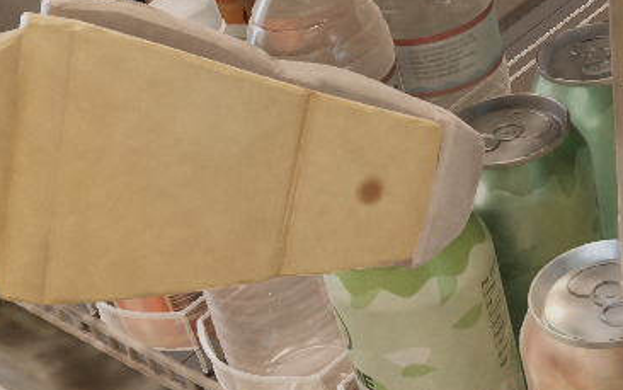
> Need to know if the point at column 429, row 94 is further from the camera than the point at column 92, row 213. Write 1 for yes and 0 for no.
1
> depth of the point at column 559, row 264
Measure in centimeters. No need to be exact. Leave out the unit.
43
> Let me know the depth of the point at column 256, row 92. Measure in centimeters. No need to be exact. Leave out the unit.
21
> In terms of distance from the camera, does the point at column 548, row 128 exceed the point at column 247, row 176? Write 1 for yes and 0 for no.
1
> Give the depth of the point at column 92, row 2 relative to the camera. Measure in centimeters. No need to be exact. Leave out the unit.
22
